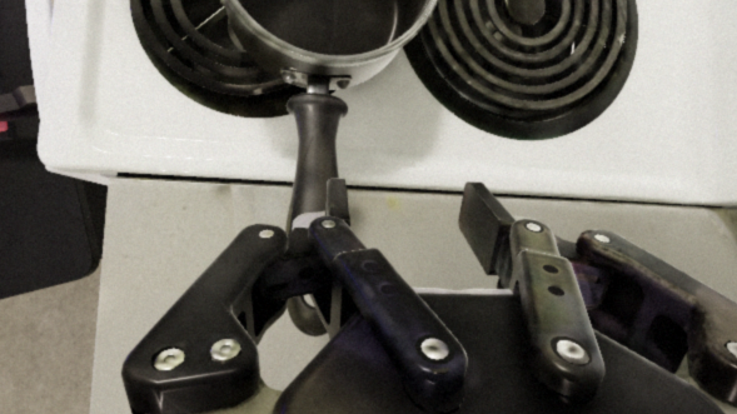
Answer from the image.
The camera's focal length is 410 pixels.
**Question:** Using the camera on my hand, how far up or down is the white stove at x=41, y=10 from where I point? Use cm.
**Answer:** 7.0 centimeters up.

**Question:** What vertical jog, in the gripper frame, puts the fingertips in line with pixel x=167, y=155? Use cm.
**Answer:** 2.6 centimeters down.

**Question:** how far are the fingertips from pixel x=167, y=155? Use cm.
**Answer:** Around 20.0 centimeters.

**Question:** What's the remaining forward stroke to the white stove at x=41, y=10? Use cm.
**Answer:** Around 23.8 centimeters.

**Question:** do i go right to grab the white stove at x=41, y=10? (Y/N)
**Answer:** N.

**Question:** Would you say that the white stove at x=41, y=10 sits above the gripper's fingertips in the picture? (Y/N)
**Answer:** Y.

